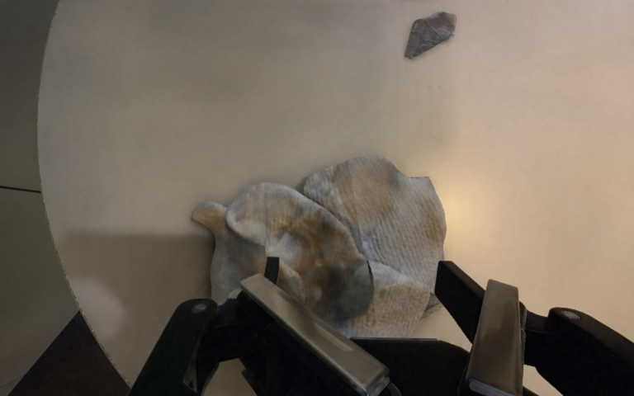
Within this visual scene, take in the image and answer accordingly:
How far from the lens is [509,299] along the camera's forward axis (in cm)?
9.4

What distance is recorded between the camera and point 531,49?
0.30m

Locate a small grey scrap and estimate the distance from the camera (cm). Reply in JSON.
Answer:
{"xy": [429, 29], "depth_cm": 30.3}

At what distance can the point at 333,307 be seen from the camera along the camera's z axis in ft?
0.77

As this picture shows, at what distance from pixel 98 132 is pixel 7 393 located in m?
1.80

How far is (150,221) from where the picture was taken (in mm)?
277

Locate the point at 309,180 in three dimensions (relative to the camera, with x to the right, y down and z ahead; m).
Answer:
(-0.007, -0.017, 0.258)

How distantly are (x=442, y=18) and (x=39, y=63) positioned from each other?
2.510 feet

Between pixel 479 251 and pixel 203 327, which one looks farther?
pixel 479 251

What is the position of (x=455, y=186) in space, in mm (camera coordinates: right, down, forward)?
(147, -13, 284)

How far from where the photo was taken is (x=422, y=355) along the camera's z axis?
80 millimetres

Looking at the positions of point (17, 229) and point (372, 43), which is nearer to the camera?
point (372, 43)

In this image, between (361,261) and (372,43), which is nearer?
(361,261)

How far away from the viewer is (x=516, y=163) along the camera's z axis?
28.8 cm

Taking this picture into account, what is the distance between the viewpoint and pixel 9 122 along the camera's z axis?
0.58 meters

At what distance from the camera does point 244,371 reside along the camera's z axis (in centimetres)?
10.8

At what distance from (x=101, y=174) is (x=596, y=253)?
0.52 m

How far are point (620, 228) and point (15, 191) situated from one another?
1.16m
